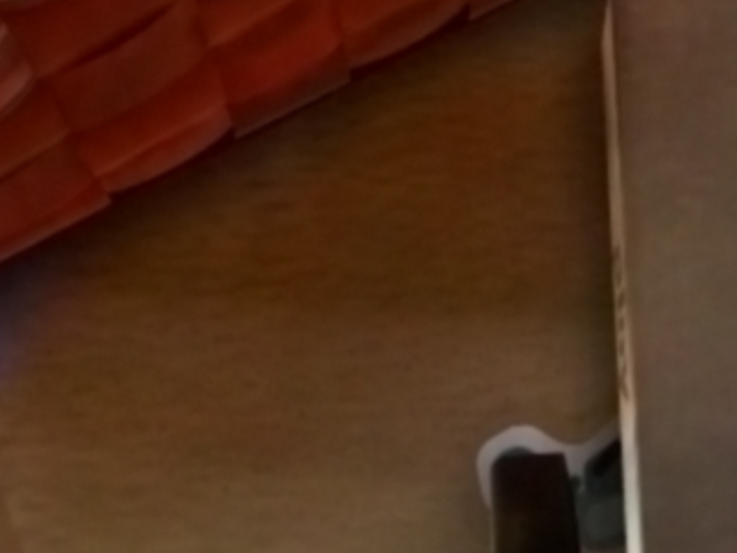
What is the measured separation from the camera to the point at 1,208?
0.179m

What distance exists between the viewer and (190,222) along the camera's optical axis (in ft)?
0.662

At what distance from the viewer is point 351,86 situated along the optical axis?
20.7 centimetres

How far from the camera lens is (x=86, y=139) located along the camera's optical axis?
17.7cm

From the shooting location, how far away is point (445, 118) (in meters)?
0.205

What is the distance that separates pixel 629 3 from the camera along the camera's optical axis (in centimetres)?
19.3

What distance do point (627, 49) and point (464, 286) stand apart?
32 mm

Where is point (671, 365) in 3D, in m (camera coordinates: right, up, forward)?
(0.031, -0.009, 0.177)

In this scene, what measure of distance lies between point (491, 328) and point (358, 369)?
16 millimetres

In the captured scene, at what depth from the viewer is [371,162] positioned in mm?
203

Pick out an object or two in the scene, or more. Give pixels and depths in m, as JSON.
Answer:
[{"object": "wooden block", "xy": [701, 144], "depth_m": 0.186}]

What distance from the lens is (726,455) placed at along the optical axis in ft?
0.566

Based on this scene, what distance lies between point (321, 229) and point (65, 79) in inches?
1.81

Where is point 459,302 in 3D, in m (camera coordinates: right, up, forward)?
(0.010, -0.003, 0.196)
